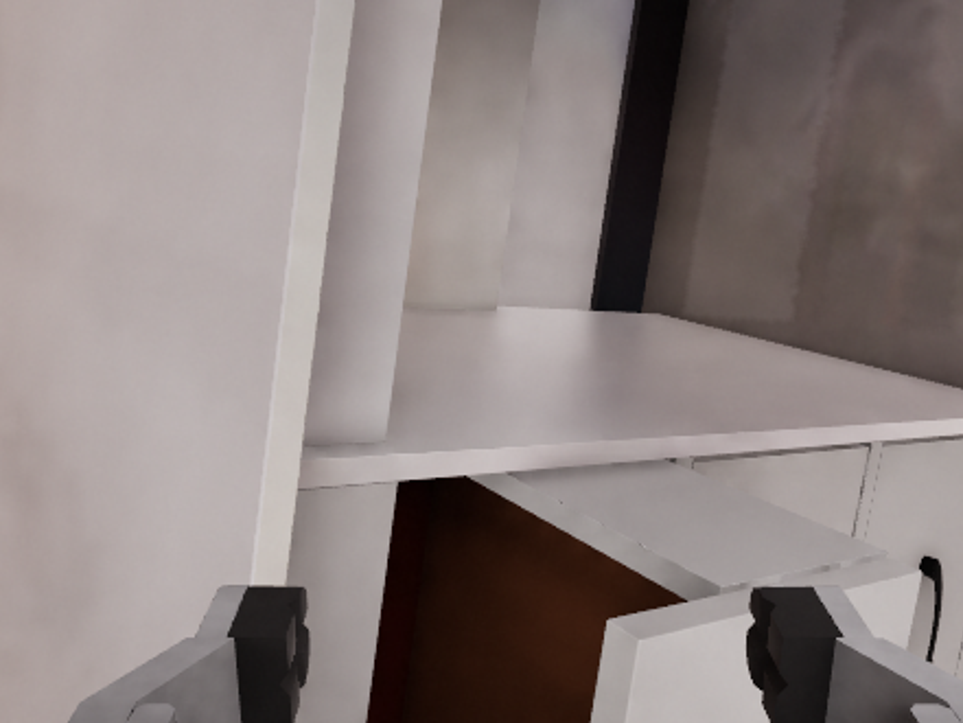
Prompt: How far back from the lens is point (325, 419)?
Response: 39.6 cm

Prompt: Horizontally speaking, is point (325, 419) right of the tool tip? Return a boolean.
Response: False

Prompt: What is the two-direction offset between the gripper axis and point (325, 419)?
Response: 7.4 cm left / 5.5 cm down

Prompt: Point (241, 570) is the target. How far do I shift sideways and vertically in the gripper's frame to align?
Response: 8.7 cm left / 7.0 cm down

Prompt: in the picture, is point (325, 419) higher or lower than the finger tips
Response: Higher

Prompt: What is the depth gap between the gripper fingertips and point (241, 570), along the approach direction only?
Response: 12.8 cm

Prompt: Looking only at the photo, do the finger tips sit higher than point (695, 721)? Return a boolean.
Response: True

